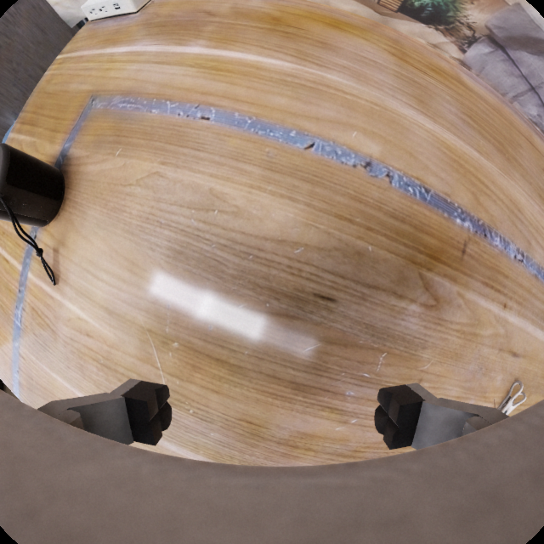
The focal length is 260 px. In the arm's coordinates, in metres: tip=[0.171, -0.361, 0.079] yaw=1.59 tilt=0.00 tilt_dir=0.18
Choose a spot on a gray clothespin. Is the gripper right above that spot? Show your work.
Gray clothespin: pixel (503, 405)
Going straight down, the gripper lands at: (274, 326)
Gap right in the picture ≈ 0.316 m
Gap up in the picture ≈ -0.130 m
Picture right, in the arm's axes = (cos(yaw), sin(yaw)) = (cos(1.59), sin(1.59)) = (-0.019, 1.000)
Picture up, in the arm's axes = (-sin(yaw), cos(yaw)) = (-1.000, -0.019)
Move = gap right · picture right + gap up · picture up = 0.316 · (-0.019, 1.000) + (-0.130) · (-1.000, -0.019) = (0.124, 0.318) m
New position = tip + move = (0.171, -0.361) + (0.124, 0.318) = (0.295, -0.043) m
Length of the move = √(0.124² + 0.318²) = 0.341 m
Lined up (within 0.02 m)? 0.341 ≥ 0.02, so no
